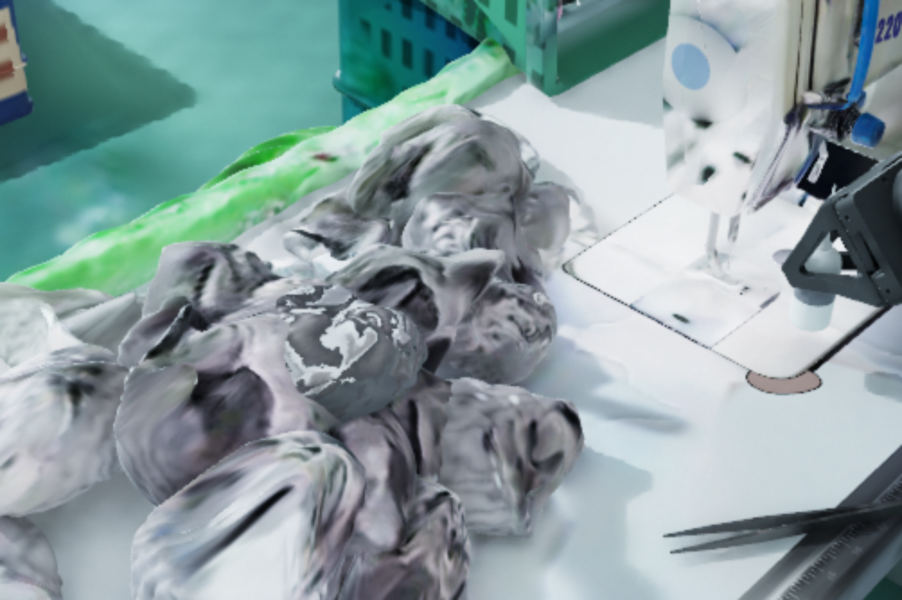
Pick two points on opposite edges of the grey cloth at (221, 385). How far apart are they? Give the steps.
Real span ≈ 9.0 cm
Edges: (115, 428), (283, 360)
Span in pixels = sqrt((283 - 115)^2 + (428 - 360)^2) = 181 px
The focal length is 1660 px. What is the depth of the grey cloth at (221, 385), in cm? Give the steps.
Depth = focal length * real span / span in pixels = 1660 * 9.0 / 181 = 82.5 cm
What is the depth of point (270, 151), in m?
1.19
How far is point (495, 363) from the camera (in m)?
0.98
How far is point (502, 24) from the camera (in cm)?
127.3
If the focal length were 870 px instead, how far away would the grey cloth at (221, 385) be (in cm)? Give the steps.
Depth = focal length * real span / span in pixels = 870 * 9.0 / 181 = 43.3 cm
